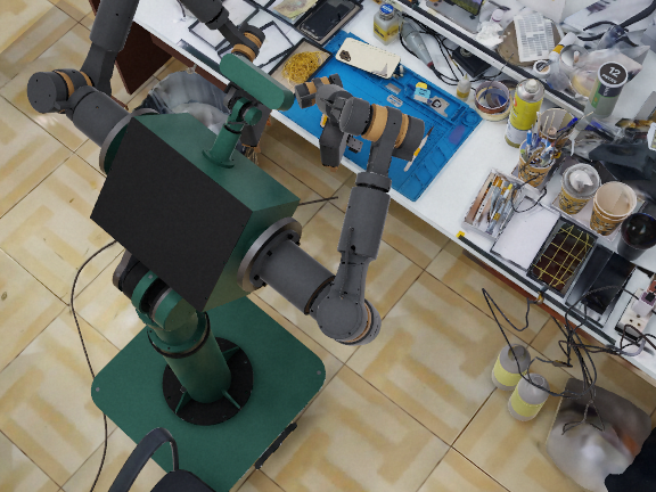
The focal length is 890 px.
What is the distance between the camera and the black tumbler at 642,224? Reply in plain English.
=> The depth is 1.94 m.
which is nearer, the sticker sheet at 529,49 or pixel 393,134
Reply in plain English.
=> Pixel 393,134 is nearer the lens.
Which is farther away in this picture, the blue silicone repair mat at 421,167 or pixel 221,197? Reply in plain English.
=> The more distant is the blue silicone repair mat at 421,167.
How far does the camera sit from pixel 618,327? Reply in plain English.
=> Roughly 1.96 m.
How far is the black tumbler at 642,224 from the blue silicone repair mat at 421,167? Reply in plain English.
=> Approximately 0.53 m.
